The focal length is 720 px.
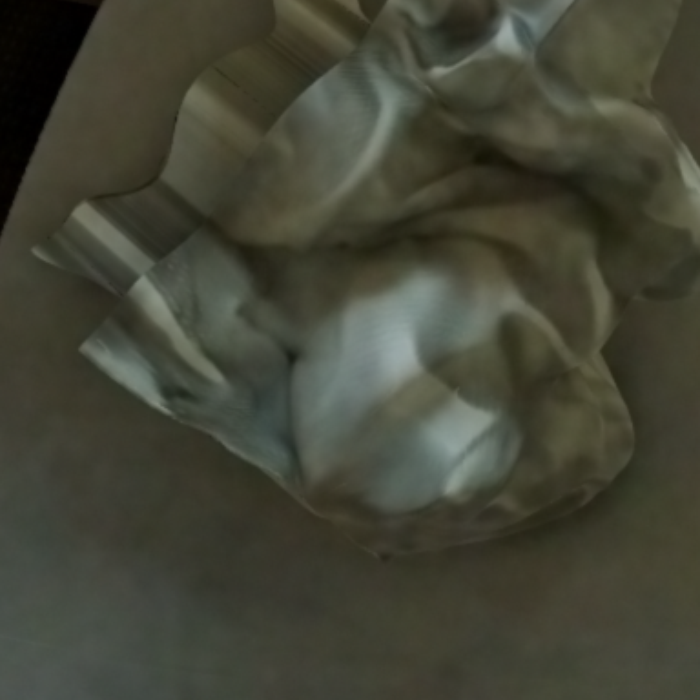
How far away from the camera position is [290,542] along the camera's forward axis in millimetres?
256

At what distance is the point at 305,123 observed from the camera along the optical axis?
173 mm

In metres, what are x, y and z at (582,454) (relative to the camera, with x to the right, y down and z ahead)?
(0.065, 0.030, 0.192)

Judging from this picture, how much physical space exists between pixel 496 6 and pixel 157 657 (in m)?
0.251

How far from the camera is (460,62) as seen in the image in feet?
0.491

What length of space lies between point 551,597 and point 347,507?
0.430ft

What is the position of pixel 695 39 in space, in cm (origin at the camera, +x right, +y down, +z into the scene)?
(14.6, -13.0, 25.8)

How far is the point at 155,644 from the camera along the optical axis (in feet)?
0.842

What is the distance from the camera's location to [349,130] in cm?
16.9

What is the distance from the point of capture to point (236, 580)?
256 millimetres

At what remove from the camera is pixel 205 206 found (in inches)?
8.72

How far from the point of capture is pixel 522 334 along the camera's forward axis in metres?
0.160

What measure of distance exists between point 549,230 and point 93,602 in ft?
0.712

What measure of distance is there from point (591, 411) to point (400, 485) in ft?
0.222

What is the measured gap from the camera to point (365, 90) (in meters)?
0.171

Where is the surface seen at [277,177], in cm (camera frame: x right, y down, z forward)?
(-1.8, -4.3, 17.7)

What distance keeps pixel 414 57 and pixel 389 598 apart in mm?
186
